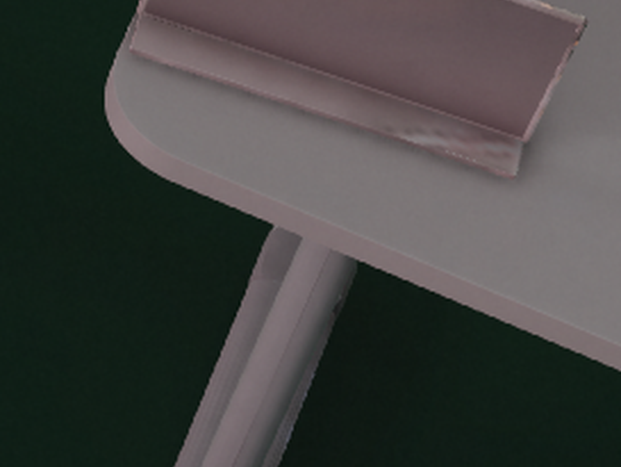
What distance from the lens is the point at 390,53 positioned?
2.63 m

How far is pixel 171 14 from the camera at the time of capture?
2.64 meters

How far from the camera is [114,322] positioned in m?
3.42

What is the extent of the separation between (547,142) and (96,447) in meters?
0.75

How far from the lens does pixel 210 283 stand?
11.345 feet

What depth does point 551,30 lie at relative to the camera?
2588 mm

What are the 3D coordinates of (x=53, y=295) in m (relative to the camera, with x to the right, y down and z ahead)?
(-0.164, 0.039, 3.417)

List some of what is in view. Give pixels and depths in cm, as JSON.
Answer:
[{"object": "card stand", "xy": [460, 46], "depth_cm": 261.2}]

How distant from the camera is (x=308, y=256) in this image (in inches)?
118.95

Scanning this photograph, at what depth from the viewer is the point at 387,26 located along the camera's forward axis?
2612mm

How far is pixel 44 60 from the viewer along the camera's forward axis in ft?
11.60

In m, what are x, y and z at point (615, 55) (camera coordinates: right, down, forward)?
(0.155, -0.090, 2.716)
